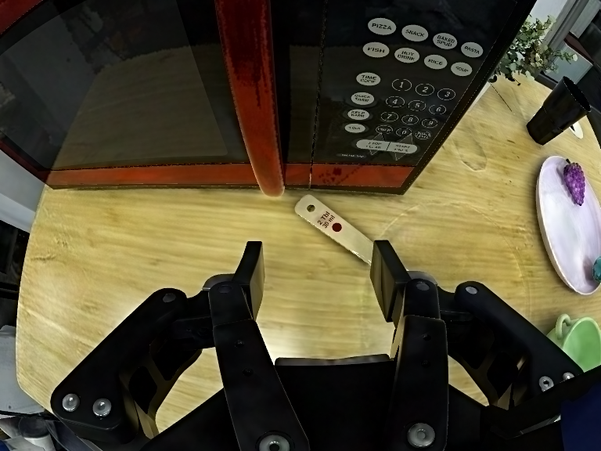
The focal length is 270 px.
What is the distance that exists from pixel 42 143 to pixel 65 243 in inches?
6.63

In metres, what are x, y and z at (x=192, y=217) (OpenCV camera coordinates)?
(-0.124, -0.009, 0.287)

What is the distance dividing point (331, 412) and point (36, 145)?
334 mm

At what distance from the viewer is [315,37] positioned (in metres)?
0.11

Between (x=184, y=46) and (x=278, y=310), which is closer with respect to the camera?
(x=184, y=46)

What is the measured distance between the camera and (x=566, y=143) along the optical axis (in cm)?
34.2

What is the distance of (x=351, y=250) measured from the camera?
0.870 feet

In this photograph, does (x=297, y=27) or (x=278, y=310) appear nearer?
(x=297, y=27)

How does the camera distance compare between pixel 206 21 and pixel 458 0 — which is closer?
pixel 458 0

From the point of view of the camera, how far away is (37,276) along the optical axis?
259 millimetres

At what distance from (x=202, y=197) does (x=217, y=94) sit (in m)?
0.17

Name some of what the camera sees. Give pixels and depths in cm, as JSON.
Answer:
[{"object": "black cup", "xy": [570, 99], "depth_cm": 22.1}, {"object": "beige ladle", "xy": [356, 243], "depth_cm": 26.7}, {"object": "purple toy", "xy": [574, 184], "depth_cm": 28.0}, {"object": "green plant", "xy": [533, 55], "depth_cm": 19.3}]

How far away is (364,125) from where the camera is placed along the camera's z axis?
17.2cm

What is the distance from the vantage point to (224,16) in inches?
2.56

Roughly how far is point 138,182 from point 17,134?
0.16 metres

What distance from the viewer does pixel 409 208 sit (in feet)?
0.96

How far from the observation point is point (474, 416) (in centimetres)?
3.8

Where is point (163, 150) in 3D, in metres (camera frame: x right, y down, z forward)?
(-0.119, -0.065, 0.205)
